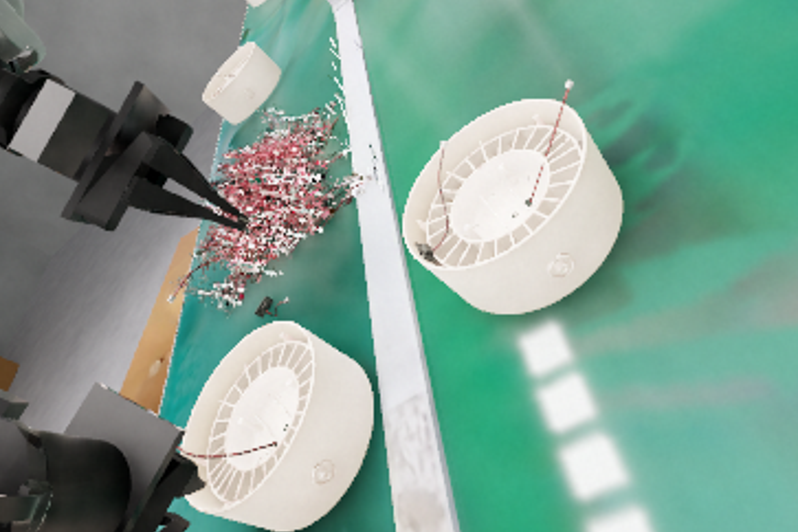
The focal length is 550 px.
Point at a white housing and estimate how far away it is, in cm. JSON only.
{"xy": [278, 423], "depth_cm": 42.7}
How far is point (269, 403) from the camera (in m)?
0.446
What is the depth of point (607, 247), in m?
0.349
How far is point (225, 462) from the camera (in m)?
0.406
